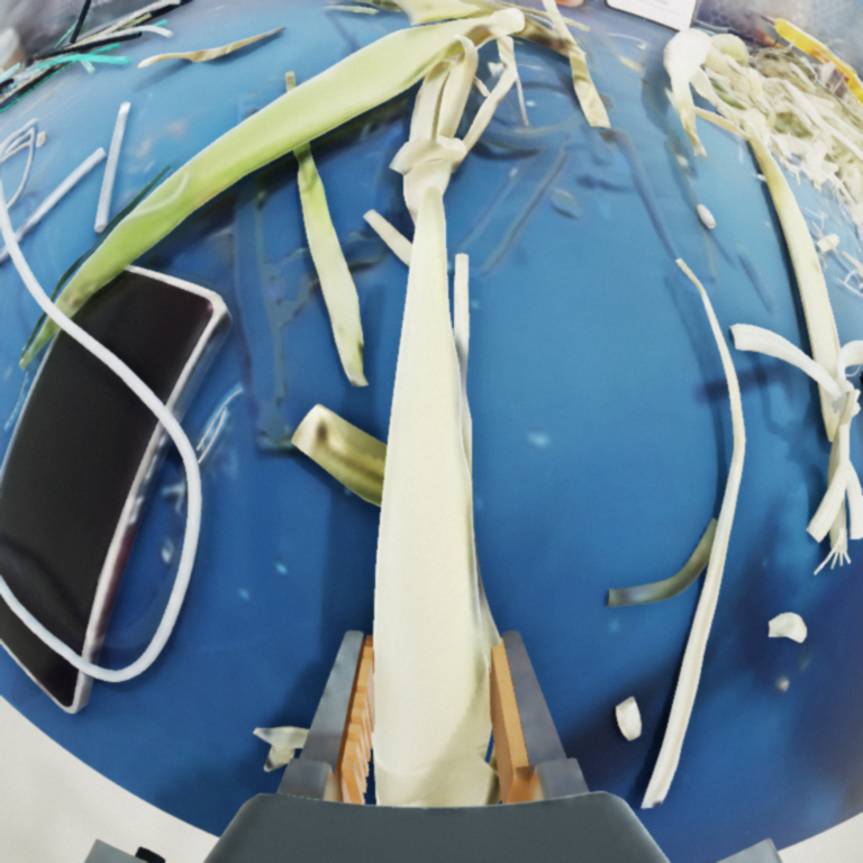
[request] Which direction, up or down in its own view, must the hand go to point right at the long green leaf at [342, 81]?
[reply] Up
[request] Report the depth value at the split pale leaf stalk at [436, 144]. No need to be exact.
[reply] 12 cm
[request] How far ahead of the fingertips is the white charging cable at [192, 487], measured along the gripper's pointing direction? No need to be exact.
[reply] 3 cm
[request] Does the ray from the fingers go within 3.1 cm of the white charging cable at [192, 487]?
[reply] No
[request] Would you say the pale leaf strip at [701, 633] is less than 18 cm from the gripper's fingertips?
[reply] Yes
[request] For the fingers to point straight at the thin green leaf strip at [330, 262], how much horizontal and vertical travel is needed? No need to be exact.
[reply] Left 3 cm; up 10 cm
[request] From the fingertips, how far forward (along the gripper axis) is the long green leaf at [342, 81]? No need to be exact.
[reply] 9 cm
